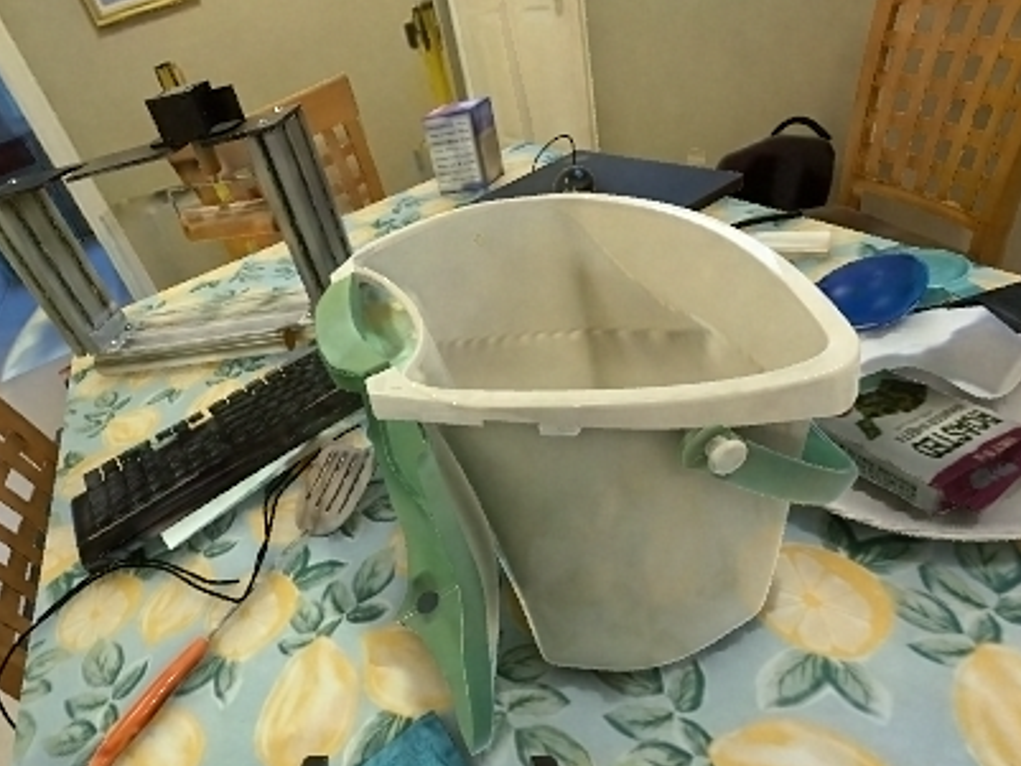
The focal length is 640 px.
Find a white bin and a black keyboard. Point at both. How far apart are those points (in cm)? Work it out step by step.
White bin: pixel (490, 400), depth: about 24.1 cm
Black keyboard: pixel (210, 449), depth: about 64.2 cm
Offset across the image: about 24.2 cm
Depth offset = 64.2 - 24.1 = 40.1 cm
Total distance = sqrt(offset across the image^2 + depth offset^2) = sqrt(24.2^2 + 40.1^2) = 46.8 cm
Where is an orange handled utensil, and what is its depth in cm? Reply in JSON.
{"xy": [309, 525], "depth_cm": 55.6}
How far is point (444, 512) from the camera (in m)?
0.259
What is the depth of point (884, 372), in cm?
47.0
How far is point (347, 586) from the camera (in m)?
0.497
